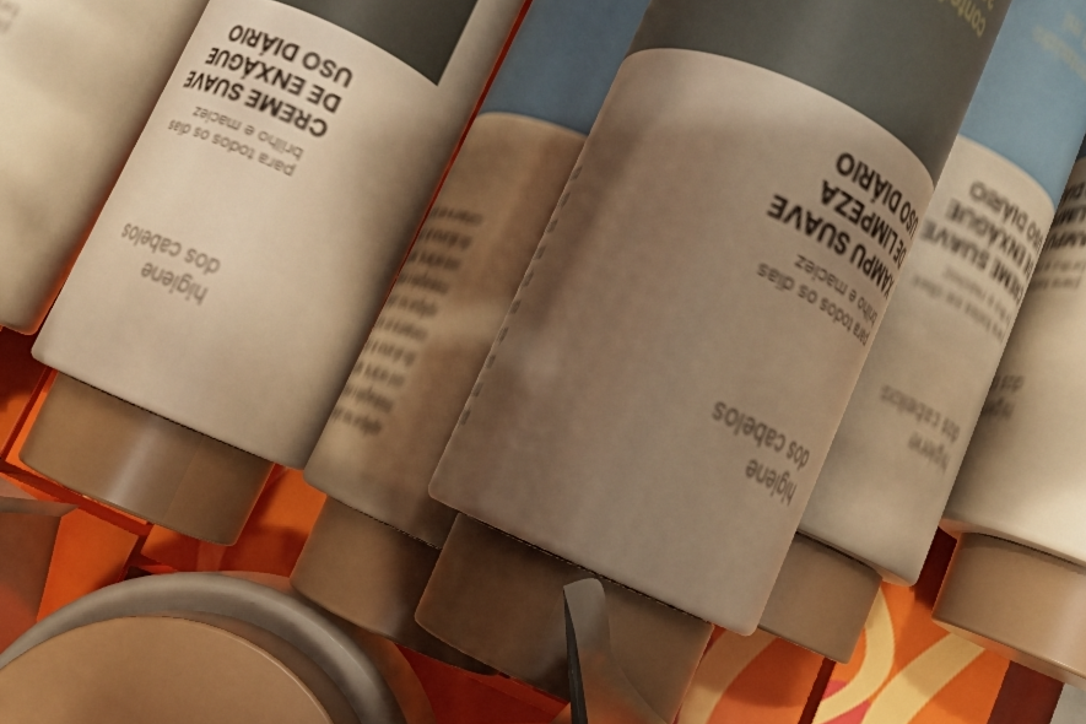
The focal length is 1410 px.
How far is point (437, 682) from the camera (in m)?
0.30
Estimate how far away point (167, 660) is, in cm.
23.7
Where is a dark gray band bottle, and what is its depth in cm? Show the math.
Pixel: (686, 325)
Edges: (601, 107), (913, 239)
Size in pixels = sqrt((913 - 601)^2 + (239 - 107)^2) = 339 px
Actual size ≈ 5.5 cm
Distance from the camera = focal length * actual size / size in pixels = 1410 * 5.5 / 339 = 22.9 cm
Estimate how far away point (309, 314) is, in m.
0.27
